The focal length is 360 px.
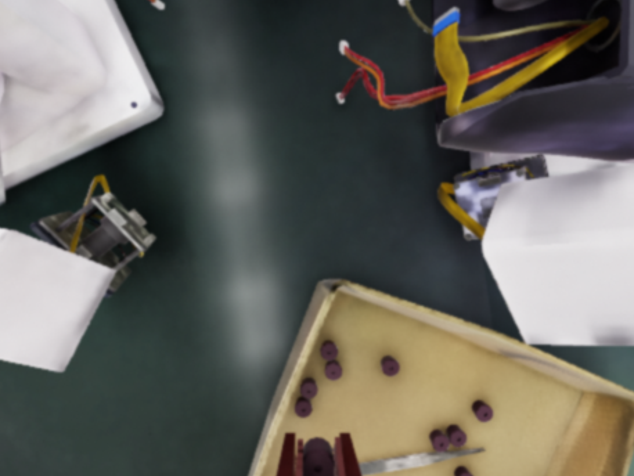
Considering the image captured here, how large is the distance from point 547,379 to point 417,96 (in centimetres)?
24.6

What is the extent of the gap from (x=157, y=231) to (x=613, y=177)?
0.872 ft

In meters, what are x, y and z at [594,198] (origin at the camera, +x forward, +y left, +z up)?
(0.130, -0.099, 0.014)

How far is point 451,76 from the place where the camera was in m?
0.15

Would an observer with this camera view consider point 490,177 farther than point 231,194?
No

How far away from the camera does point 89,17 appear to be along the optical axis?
23.7 centimetres

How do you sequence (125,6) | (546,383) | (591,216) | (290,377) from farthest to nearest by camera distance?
1. (546,383)
2. (125,6)
3. (290,377)
4. (591,216)

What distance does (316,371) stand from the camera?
0.895 ft

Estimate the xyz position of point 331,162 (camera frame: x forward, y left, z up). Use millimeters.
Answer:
(267, -11, 56)

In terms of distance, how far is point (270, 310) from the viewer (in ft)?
0.89

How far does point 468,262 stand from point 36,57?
0.30 m

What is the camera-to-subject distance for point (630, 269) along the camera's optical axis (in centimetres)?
11.6

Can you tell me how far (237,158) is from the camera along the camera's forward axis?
0.869 ft

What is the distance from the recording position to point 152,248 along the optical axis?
267mm

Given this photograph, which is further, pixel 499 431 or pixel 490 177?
pixel 499 431

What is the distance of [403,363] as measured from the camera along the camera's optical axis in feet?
0.90

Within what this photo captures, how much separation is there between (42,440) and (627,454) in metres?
0.41
